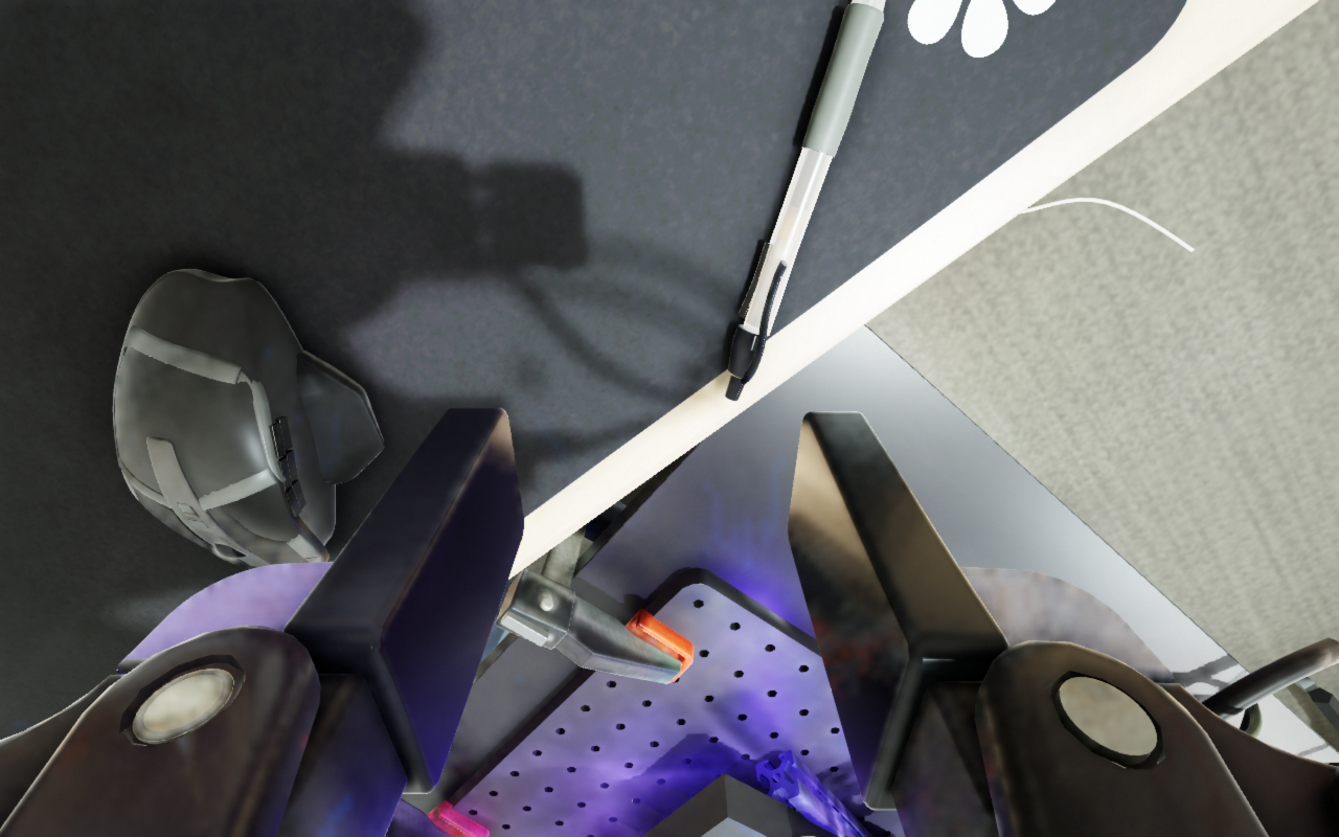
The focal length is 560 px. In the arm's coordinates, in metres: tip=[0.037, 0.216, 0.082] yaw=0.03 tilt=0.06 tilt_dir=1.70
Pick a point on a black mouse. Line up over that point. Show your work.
Black mouse: at (218, 368)
Where the gripper would land: (667, 275)
Offset right in the image ~ -0.144 m
Offset up in the image ~ -0.023 m
Image right, in the arm's axes = (cos(yaw), sin(yaw)) = (cos(0.03), sin(0.03)) = (1.000, 0.030)
Image up, in the arm's axes = (-sin(yaw), cos(yaw)) = (-0.030, 1.000)
Move = offset right * image right + offset up * image up = -0.144 * (1.000, 0.030) + (-0.023) * (-0.030, 1.000) = (-0.143, -0.027) m
Target = tip + move = (0.037, 0.216) + (-0.143, -0.027) = (-0.106, 0.189) m
Distance to move = sqrt((-0.143)**2 + (-0.027)**2) = 0.146 m
Lined up to begin with (within 0.02 m)? 0.146 >= 0.02, so no
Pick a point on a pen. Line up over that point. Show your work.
Pen: at (784, 246)
Where the gripper would land: (667, 275)
Offset right in the image ~ 0.038 m
Offset up in the image ~ 0.011 m
Image right, in the arm's axes = (cos(yaw), sin(yaw)) = (cos(0.03), sin(0.03)) = (1.000, 0.030)
Image up, in the arm's axes = (-sin(yaw), cos(yaw)) = (-0.030, 1.000)
Move = offset right * image right + offset up * image up = 0.038 * (1.000, 0.030) + 0.011 * (-0.030, 1.000) = (0.038, 0.012) m
Target = tip + move = (0.037, 0.216) + (0.038, 0.012) = (0.075, 0.228) m
Distance to move = sqrt(0.038**2 + 0.012**2) = 0.040 m
Lined up to begin with (within 0.02 m)? 0.040 >= 0.02, so no
